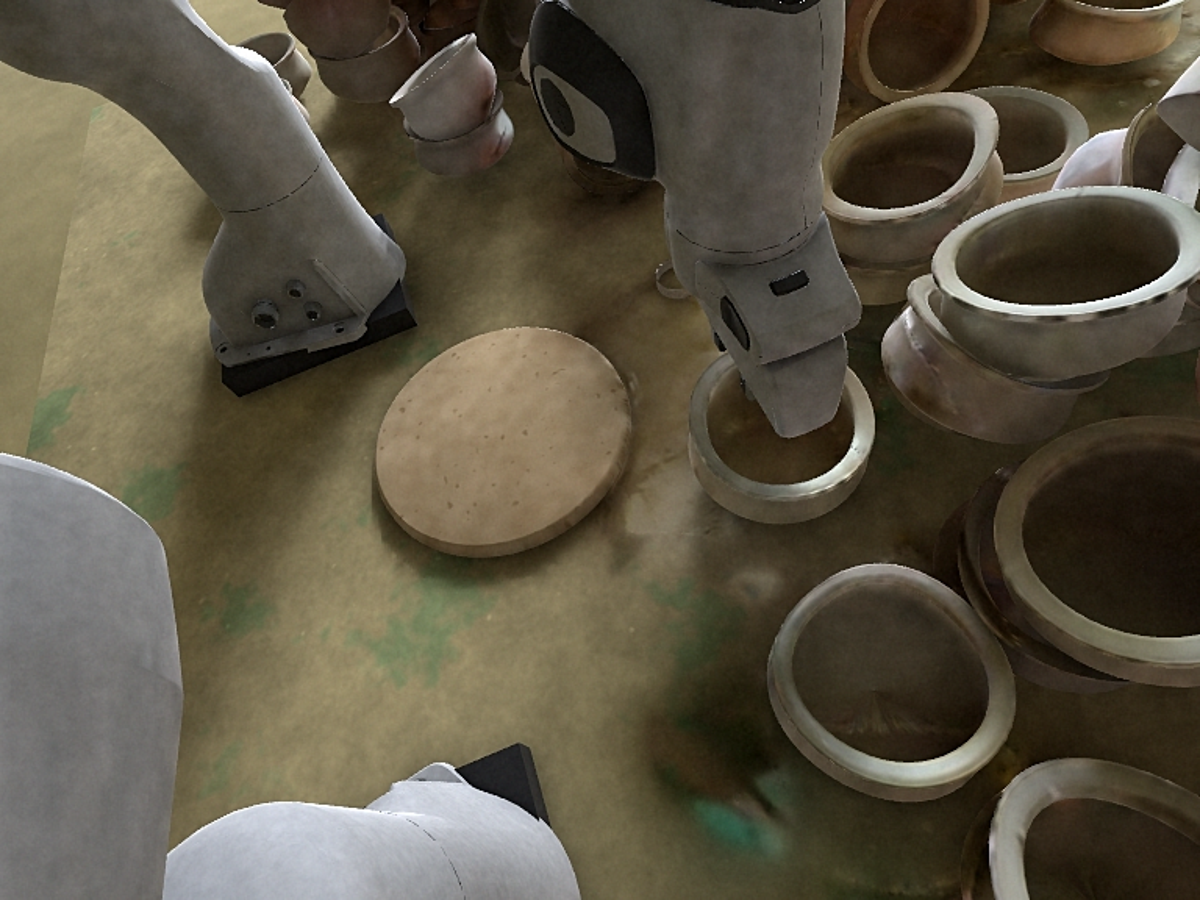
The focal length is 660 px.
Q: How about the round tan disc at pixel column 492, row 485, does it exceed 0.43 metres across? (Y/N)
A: N.
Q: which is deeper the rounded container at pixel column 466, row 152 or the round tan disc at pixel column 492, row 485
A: The rounded container.
